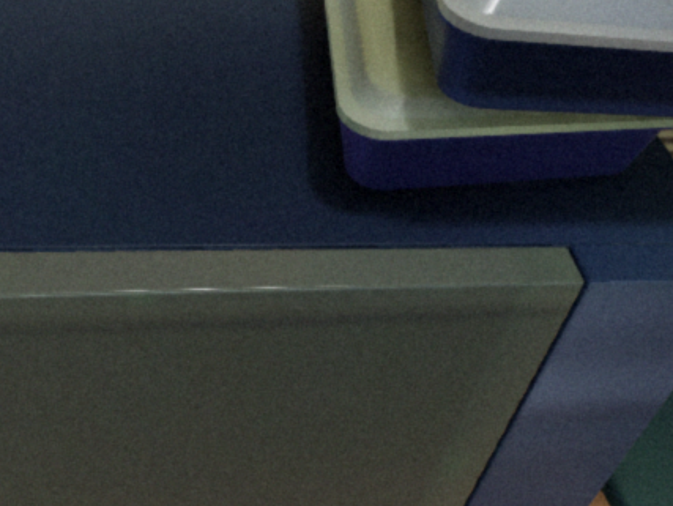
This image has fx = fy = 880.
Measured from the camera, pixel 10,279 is 14in away.
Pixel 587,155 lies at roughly 17in from the camera.
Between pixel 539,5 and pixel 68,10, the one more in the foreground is pixel 539,5.
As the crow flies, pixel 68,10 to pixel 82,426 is 9in.
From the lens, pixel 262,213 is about 16in away.
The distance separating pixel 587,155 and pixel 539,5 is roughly 5in.
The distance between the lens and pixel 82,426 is 16in.
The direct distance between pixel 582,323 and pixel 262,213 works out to 7in.
